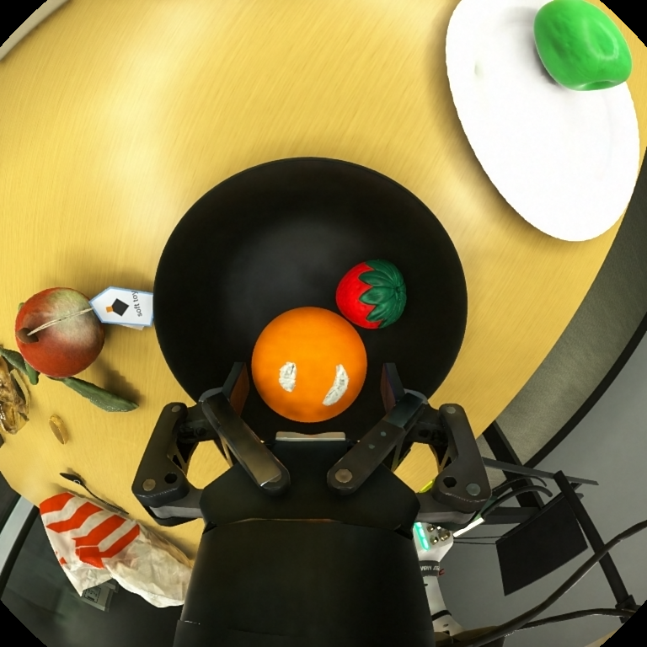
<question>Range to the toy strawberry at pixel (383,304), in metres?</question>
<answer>~0.159 metres</answer>
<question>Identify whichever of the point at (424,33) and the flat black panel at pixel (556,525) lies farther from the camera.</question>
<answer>the flat black panel at pixel (556,525)</answer>
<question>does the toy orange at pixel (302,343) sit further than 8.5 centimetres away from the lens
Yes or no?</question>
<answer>yes</answer>
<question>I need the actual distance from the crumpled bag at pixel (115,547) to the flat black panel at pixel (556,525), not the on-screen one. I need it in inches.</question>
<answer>~50.0 inches</answer>
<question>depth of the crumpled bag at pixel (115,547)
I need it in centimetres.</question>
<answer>~32.4 centimetres</answer>
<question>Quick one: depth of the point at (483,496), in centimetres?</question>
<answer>~8.4 centimetres</answer>
